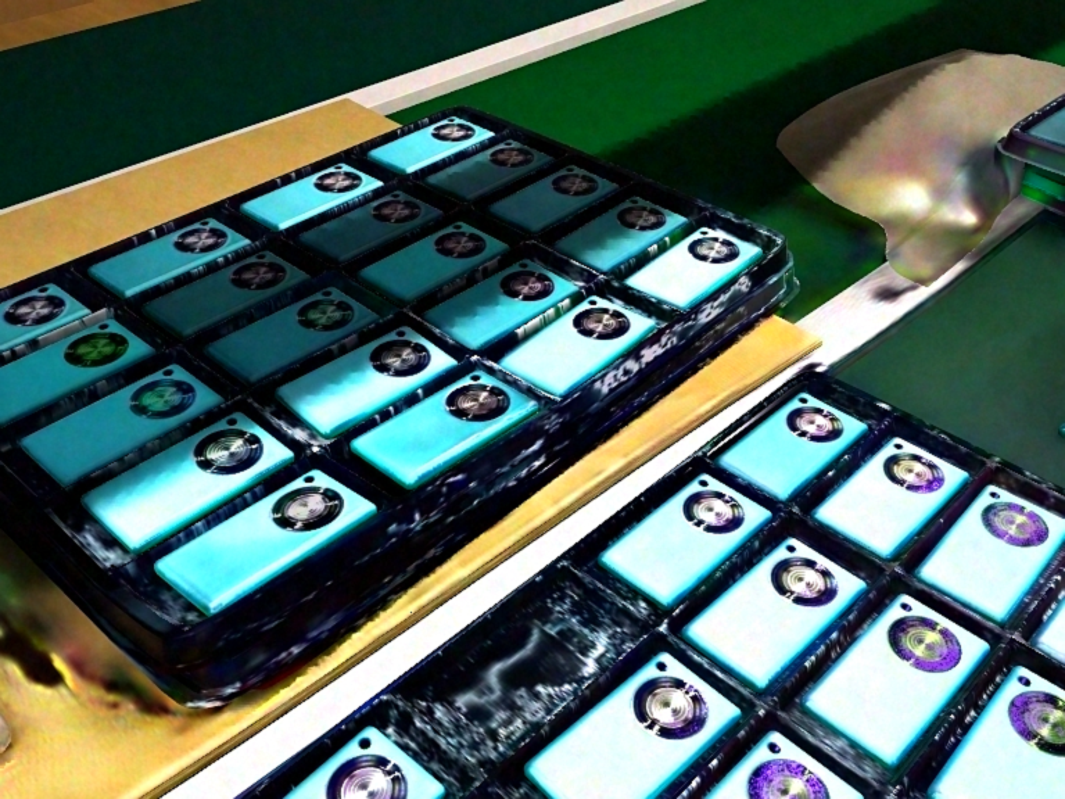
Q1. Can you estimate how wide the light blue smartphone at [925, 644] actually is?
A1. about 0.055 metres

